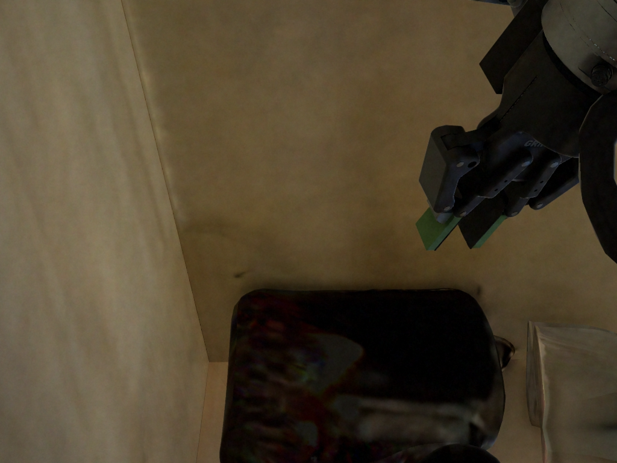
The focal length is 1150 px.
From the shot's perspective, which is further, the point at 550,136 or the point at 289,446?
the point at 289,446

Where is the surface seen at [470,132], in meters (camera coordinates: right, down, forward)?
(0.099, -0.060, 0.700)

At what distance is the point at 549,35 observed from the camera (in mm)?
649

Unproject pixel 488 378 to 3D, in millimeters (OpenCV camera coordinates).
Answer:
(168, 137, 1069)

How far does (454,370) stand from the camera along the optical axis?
3.445 feet

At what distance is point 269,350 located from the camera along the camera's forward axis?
1.050m

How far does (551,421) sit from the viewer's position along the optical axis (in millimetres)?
1031

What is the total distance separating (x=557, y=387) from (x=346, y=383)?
0.611 ft

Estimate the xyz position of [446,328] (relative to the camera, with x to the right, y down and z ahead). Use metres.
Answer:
(0.130, 0.092, 1.079)

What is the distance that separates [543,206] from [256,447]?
34.3 cm

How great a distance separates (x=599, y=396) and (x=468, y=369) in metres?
0.122

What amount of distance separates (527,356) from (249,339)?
284 mm

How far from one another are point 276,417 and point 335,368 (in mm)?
80

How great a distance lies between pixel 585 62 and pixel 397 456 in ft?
1.575

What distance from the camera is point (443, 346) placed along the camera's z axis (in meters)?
1.065

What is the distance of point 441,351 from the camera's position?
3.484 ft

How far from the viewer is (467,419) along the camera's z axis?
1.037 m

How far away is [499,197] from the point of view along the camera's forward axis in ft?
2.533

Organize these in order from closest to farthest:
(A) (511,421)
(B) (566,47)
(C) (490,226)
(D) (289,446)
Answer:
(B) (566,47) → (C) (490,226) → (D) (289,446) → (A) (511,421)

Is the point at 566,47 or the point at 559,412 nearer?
the point at 566,47

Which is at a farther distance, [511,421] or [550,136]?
[511,421]

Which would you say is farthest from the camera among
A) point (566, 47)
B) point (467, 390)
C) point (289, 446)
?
point (467, 390)

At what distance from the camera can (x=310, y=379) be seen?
1.032 m
